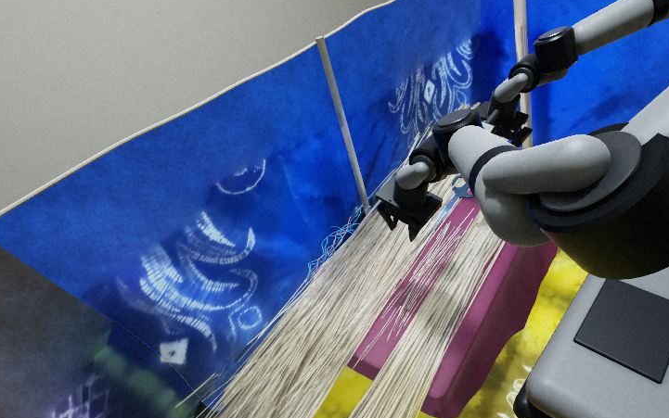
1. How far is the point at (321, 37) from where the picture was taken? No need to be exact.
29 inches
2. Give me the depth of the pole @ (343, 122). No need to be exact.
33 inches
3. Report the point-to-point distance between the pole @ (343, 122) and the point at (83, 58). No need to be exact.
56 inches
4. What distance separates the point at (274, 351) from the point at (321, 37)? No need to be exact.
24 inches
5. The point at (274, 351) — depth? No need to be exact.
28 inches
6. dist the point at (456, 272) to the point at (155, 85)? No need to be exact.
69 inches
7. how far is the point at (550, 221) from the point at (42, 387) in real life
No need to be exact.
24 inches
